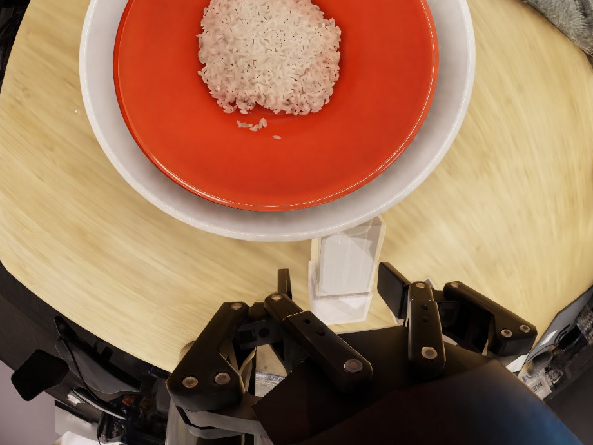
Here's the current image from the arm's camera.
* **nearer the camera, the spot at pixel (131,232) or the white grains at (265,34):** white grains at (265,34)
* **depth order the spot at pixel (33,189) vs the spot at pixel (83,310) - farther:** spot at pixel (83,310)
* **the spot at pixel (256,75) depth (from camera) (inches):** 4
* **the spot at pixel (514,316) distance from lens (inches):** 3
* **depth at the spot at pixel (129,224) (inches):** 6
